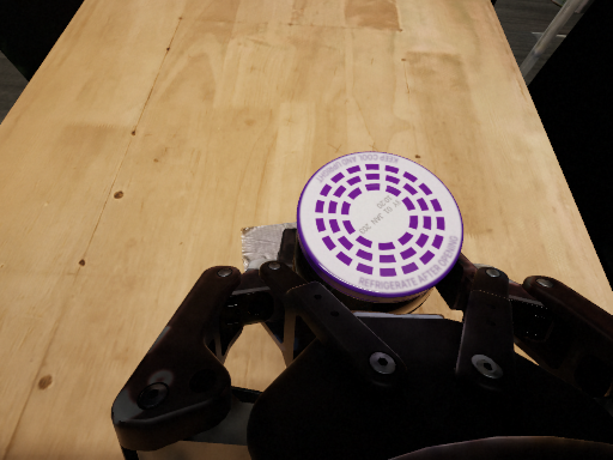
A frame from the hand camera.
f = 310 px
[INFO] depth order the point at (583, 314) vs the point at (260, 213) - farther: The point at (260, 213)
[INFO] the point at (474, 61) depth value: 40.4 centimetres
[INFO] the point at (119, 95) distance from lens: 35.4 centimetres
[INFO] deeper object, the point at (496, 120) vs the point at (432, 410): The point at (496, 120)
